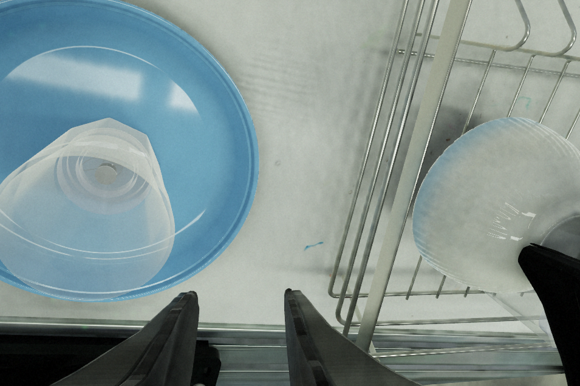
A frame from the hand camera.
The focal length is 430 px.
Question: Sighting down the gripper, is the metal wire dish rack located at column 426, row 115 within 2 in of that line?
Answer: No.

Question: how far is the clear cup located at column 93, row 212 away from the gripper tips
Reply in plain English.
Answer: Around 6 in to the clear cup located at column 93, row 212.

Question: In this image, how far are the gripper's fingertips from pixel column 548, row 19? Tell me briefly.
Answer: 12 in in a straight line.

